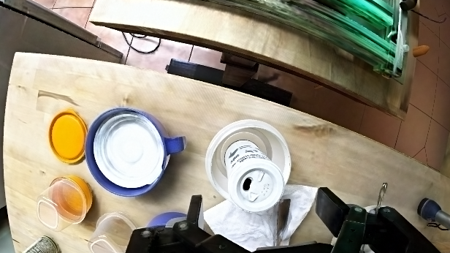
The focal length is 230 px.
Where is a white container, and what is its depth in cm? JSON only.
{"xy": [256, 170], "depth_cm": 18.5}
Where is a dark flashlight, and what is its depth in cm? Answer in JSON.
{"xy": [429, 212], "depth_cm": 28.6}
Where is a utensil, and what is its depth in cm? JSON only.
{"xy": [279, 236], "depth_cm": 30.8}
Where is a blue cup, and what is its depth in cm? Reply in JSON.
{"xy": [177, 145], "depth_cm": 25.1}
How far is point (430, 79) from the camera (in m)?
1.104
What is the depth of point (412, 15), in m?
0.285
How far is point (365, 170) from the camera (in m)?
0.303
